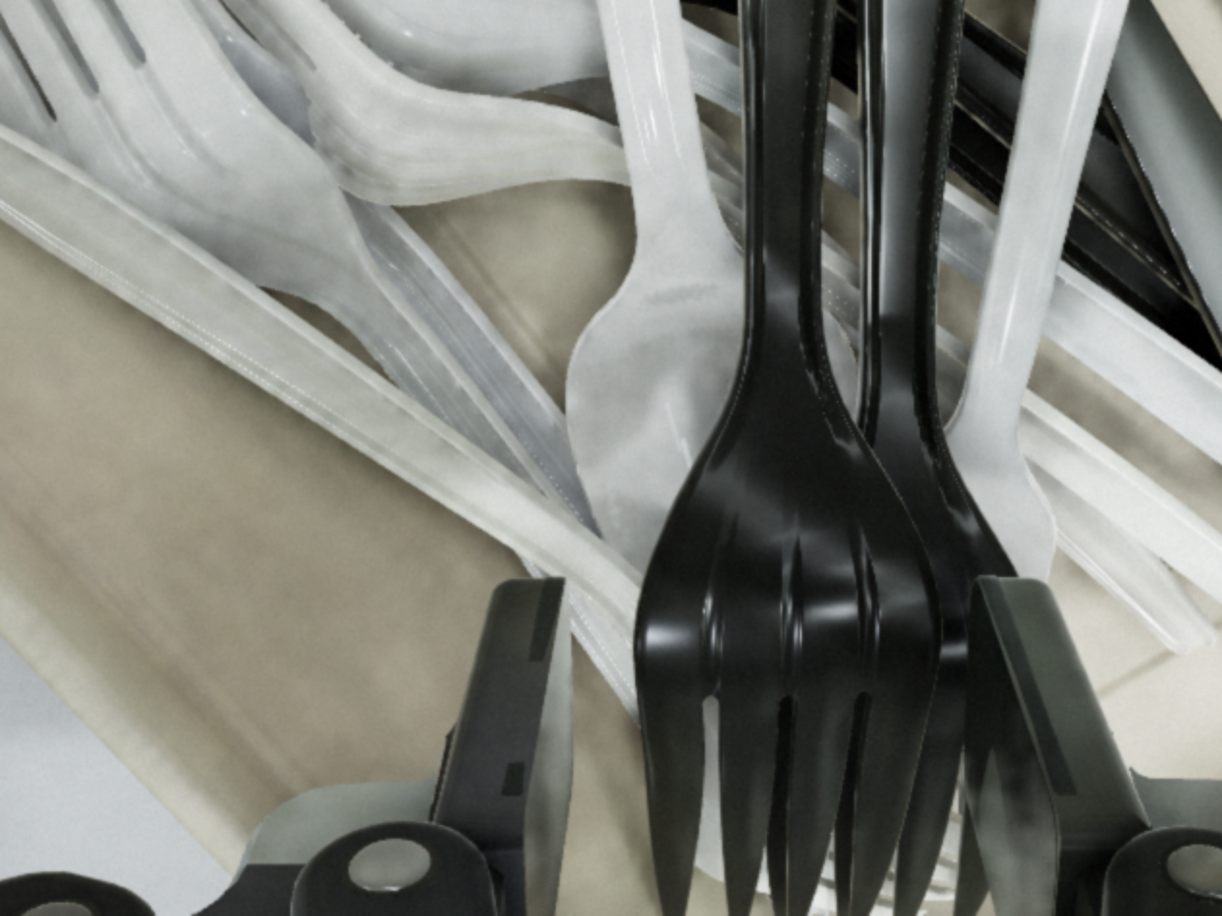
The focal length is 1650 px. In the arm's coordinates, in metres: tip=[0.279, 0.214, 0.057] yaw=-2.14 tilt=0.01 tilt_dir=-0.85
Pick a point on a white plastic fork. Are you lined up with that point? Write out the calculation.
White plastic fork: pixel (221, 144)
Going straight down, the gripper lands at: (769, 655)
Error right in the image ≈ -0.048 m
Error up in the image ≈ 0.045 m
Image right, in the arm's axes = (cos(yaw), sin(yaw)) = (cos(-2.14), sin(-2.14)) = (-0.539, -0.842)
Image up, in the arm's axes = (-sin(yaw), cos(yaw)) = (0.842, -0.539)
Move = error right * image right + error up * image up = -0.048 * (-0.539, -0.842) + 0.045 * (0.842, -0.539) = (0.064, 0.016) m
Goal = tip + move = (0.279, 0.214) + (0.064, 0.016) = (0.343, 0.230) m
Length of the move = sqrt(0.064^2 + 0.016^2) = 0.066 m
Lined up (within 0.02 m)? 0.066 >= 0.02, so no
